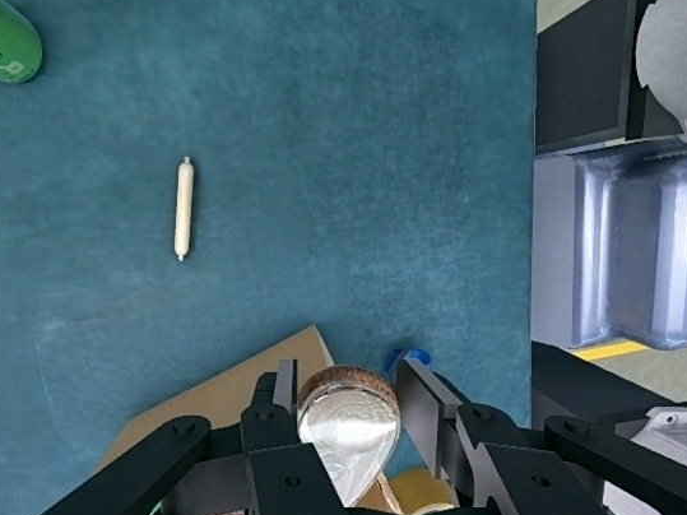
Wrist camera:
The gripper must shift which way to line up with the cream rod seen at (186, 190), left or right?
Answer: left
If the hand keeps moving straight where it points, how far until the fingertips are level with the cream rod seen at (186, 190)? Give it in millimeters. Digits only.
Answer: 207
